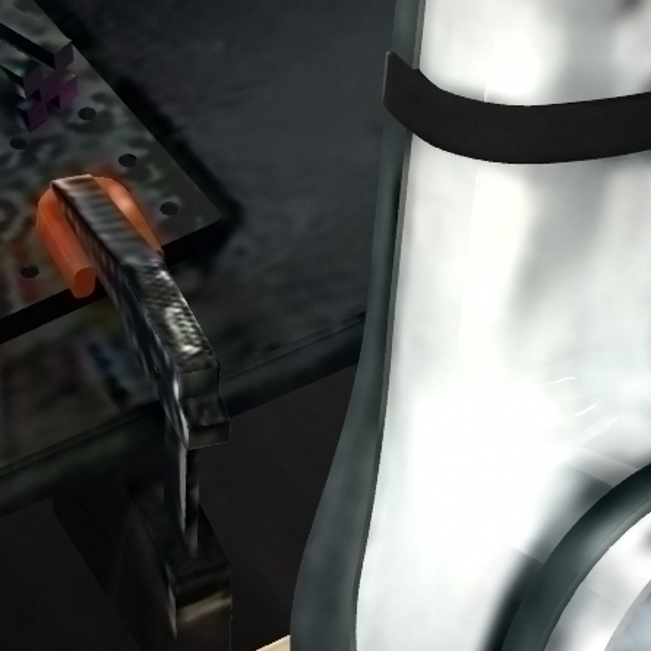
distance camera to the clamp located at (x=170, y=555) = 0.98 meters
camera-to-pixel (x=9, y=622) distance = 1.96 meters
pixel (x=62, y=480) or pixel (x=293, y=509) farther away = Pixel (x=293, y=509)
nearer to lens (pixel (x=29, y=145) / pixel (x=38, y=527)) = Pixel (x=29, y=145)
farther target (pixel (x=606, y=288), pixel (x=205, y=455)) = Pixel (x=205, y=455)
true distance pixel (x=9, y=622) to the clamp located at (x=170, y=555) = 1.00 meters
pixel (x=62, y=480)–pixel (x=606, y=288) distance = 0.35 meters
